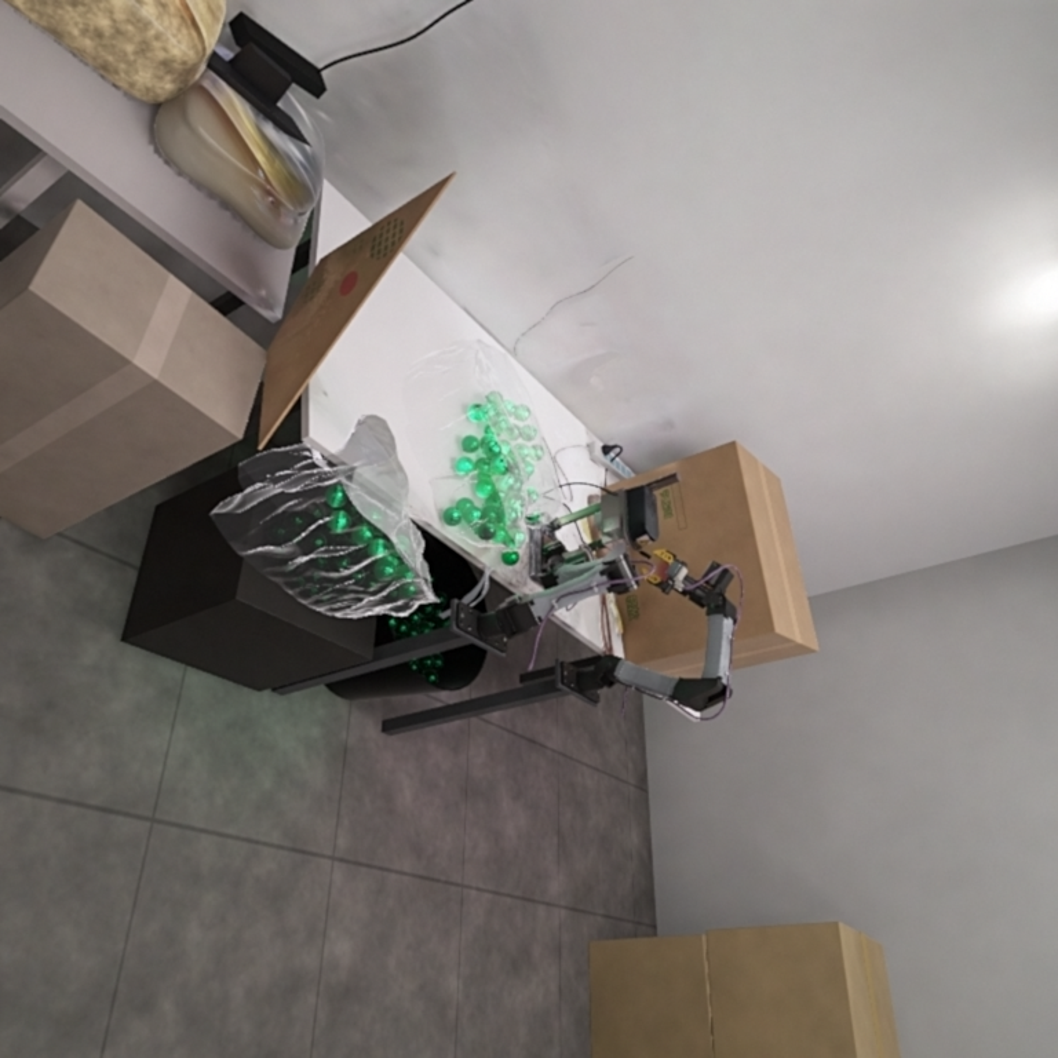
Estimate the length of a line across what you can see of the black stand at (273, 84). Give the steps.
True size ~ 9.9 cm
Opposite edges: (254, 107), (285, 71)
Apparent size = sqrt((285 - 254)**2 + (107 - 71)**2) = 48 px
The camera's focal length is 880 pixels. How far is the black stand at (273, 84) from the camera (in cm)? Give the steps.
Distance = focal length * true size / apparent size = 880 * 9.9 / 48 = 181.5 cm
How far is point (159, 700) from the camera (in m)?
2.235
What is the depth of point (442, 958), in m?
2.804
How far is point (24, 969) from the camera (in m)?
1.806
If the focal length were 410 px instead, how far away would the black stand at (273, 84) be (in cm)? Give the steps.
Distance = focal length * true size / apparent size = 410 * 9.9 / 48 = 84.6 cm
